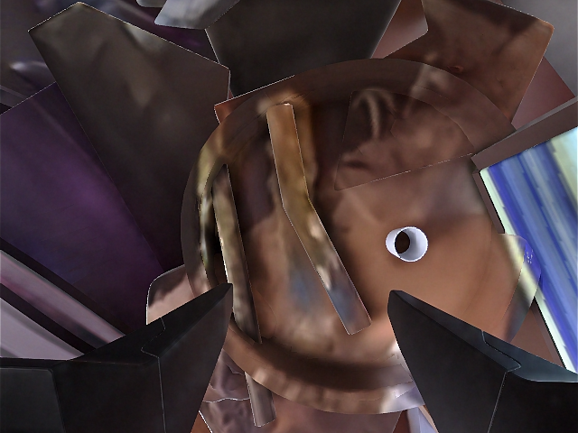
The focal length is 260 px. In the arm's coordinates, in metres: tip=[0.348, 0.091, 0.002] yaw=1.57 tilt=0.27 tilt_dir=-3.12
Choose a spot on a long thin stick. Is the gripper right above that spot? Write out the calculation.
Long thin stick: pixel (237, 253)
Where the gripper would land: (302, 268)
Gap right in the image ~ -0.043 m
Gap up in the image ~ 0.009 m
Image right, in the arm's axes = (cos(yaw), sin(yaw)) = (cos(1.57), sin(1.57)) = (0.001, 1.000)
Image up, in the arm's axes = (-sin(yaw), cos(yaw)) = (-1.000, 0.001)
Move = gap right * image right + gap up * image up = -0.043 * (0.001, 1.000) + 0.009 * (-1.000, 0.001) = (-0.009, -0.043) m
Goal = tip + move = (0.348, 0.091) + (-0.009, -0.043) = (0.339, 0.048) m
Distance to move = sqrt((-0.009)**2 + (-0.043)**2) = 0.044 m
Lined up (within 0.02 m)? 0.044 >= 0.02, so no
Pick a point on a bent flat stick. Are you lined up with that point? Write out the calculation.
Bent flat stick: pixel (281, 121)
Where the gripper would land: (302, 268)
Gap right in the image ~ -0.018 m
Gap up in the image ~ 0.096 m
Image right, in the arm's axes = (cos(yaw), sin(yaw)) = (cos(1.57), sin(1.57)) = (0.001, 1.000)
Image up, in the arm's axes = (-sin(yaw), cos(yaw)) = (-1.000, 0.001)
Move = gap right * image right + gap up * image up = -0.018 * (0.001, 1.000) + 0.096 * (-1.000, 0.001) = (-0.096, -0.018) m
Goal = tip + move = (0.348, 0.091) + (-0.096, -0.018) = (0.252, 0.073) m
Distance to move = sqrt((-0.096)**2 + (-0.018)**2) = 0.098 m
Lined up (within 0.02 m)? 0.098 >= 0.02, so no
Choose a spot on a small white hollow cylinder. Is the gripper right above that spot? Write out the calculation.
Small white hollow cylinder: pixel (417, 241)
Where the gripper would land: (302, 268)
Gap right in the image ~ 0.075 m
Gap up in the image ~ 0.022 m
Image right, in the arm's axes = (cos(yaw), sin(yaw)) = (cos(1.57), sin(1.57)) = (0.001, 1.000)
Image up, in the arm's axes = (-sin(yaw), cos(yaw)) = (-1.000, 0.001)
Move = gap right * image right + gap up * image up = 0.075 * (0.001, 1.000) + 0.022 * (-1.000, 0.001) = (-0.022, 0.075) m
Goal = tip + move = (0.348, 0.091) + (-0.022, 0.075) = (0.326, 0.166) m
Distance to move = sqrt((-0.022)**2 + 0.075**2) = 0.078 m
Lined up (within 0.02 m)? 0.078 >= 0.02, so no
